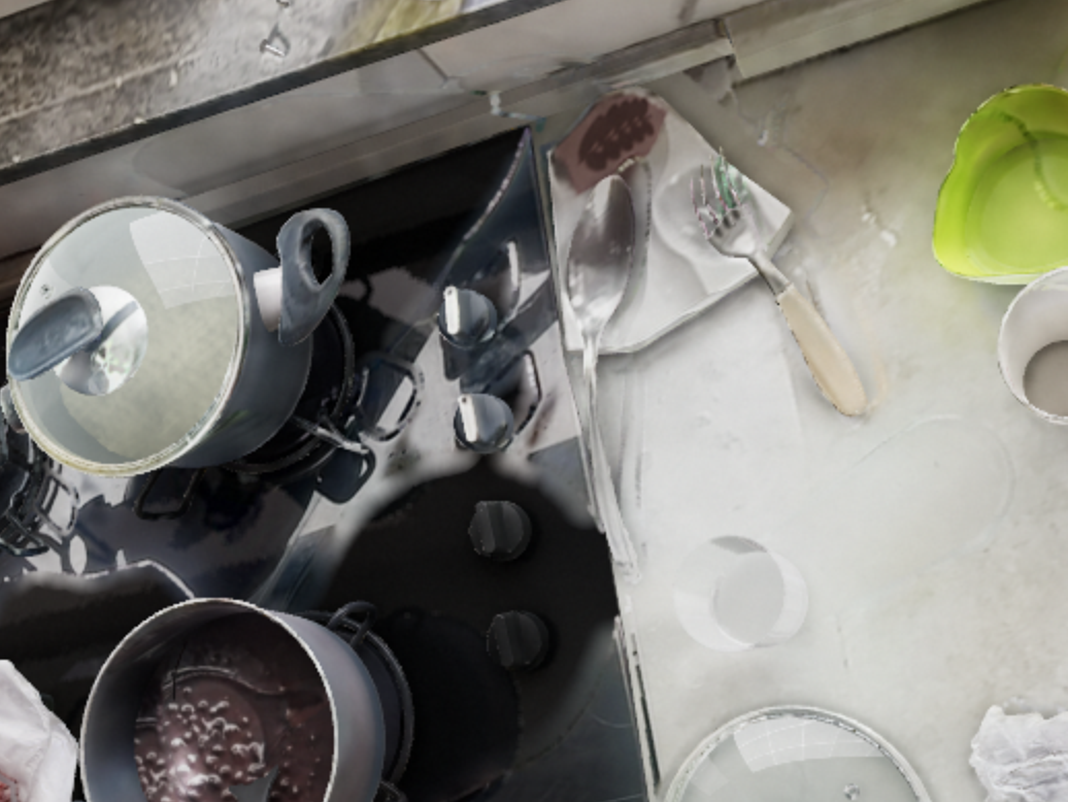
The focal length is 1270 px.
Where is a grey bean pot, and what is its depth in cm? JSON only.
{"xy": [308, 683], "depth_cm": 75.1}
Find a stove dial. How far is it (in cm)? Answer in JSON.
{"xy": [475, 312], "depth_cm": 84.1}
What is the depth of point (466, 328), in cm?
83.5
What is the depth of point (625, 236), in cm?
82.6
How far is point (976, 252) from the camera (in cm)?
78.5
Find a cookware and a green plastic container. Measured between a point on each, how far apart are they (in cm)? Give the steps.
Cookware: at (108, 302), depth ≈ 73.3 cm
Green plastic container: at (1027, 176), depth ≈ 78.6 cm
Gap in the image plane ≈ 54.9 cm
Depth gap = 78.6 - 73.3 = 5.3 cm
Straight-line distance = √(gap in the image plane² + depth gap²) = √(54.9² + 5.3²) = 55.2 cm
